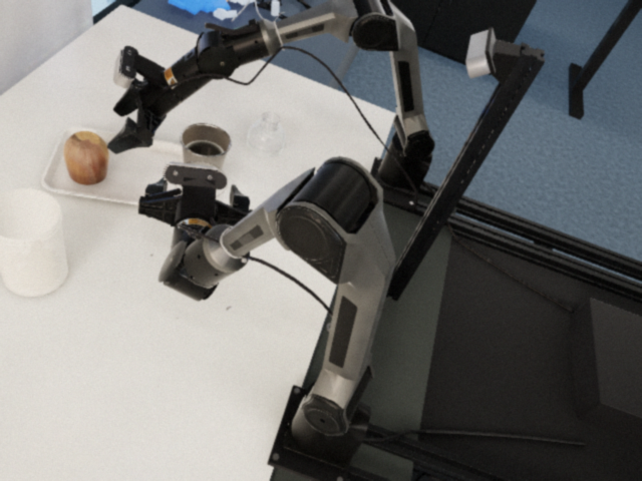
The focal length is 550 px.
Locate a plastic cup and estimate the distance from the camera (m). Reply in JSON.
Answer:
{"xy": [23, 269], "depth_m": 0.792}

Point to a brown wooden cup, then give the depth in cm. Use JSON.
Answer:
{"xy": [90, 166], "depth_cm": 97.3}

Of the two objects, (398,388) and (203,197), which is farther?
(398,388)

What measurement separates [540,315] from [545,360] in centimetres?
10.5

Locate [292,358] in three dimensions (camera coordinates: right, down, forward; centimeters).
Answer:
(-4.6, 18.9, 88.9)

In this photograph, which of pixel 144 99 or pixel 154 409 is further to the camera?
pixel 144 99

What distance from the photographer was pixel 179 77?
0.896 meters

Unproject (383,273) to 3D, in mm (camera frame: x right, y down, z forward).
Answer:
(59, 31, 524)

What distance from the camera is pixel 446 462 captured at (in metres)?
0.838

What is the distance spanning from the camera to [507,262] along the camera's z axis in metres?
1.182

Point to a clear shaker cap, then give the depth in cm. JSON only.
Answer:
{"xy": [260, 143], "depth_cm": 115.4}

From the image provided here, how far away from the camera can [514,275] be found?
1.162m

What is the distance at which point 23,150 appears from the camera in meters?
1.030

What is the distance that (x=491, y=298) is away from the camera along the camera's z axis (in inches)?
43.45

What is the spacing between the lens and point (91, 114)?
113.6 cm

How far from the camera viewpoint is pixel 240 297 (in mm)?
940

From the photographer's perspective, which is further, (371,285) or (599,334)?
(599,334)

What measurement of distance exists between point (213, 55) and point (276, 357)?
485mm

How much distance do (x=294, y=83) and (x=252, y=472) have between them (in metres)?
0.946

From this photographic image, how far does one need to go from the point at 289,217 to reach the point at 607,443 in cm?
78.8
